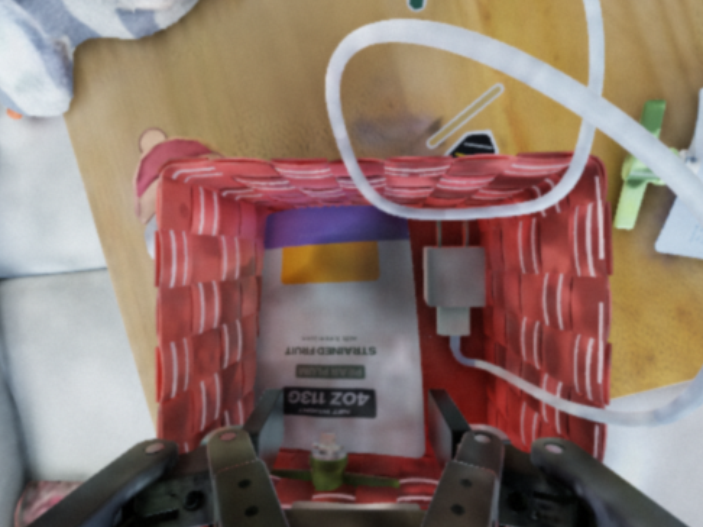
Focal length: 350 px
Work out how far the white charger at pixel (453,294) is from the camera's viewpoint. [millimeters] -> 159 mm or so.
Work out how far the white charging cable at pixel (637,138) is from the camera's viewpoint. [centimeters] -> About 5.1 cm.
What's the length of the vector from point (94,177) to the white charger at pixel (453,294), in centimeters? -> I'd say 21.3 cm.
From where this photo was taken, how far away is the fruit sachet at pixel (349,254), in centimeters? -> Somewhere near 15.8 cm.
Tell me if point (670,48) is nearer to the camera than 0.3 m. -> yep
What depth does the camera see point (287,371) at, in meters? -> About 0.163 m from the camera.
